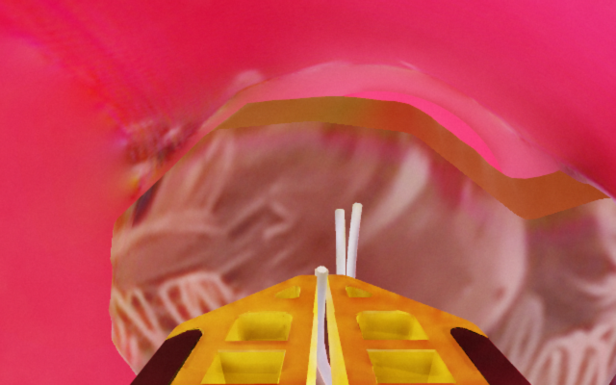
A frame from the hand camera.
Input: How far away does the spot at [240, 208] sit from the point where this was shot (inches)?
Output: ~5.8 inches
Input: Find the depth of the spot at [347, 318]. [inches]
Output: ~2.7 inches
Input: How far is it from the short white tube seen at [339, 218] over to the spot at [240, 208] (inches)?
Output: ~1.6 inches
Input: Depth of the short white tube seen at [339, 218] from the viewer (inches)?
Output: ~5.4 inches
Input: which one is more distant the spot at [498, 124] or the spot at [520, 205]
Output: the spot at [498, 124]
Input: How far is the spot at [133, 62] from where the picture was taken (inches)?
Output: ~4.7 inches
